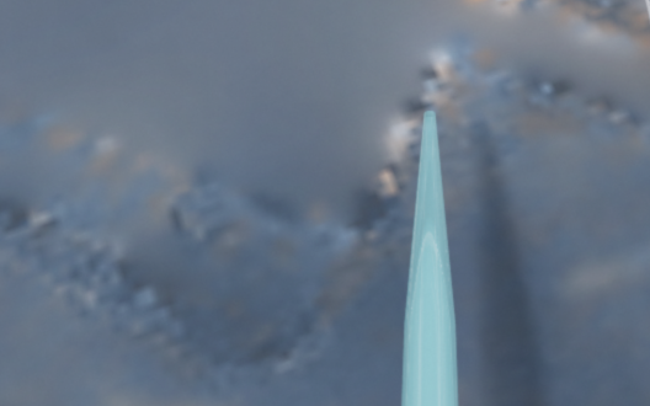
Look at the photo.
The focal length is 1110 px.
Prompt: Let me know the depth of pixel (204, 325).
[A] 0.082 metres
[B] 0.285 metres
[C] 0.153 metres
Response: [C]

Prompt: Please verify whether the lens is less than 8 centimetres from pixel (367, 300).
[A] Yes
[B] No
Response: [B]

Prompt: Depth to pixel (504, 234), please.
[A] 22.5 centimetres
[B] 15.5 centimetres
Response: [B]

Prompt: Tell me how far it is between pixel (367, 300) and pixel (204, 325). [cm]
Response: 2.2 centimetres

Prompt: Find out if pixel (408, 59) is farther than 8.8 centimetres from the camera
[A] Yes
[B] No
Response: [A]

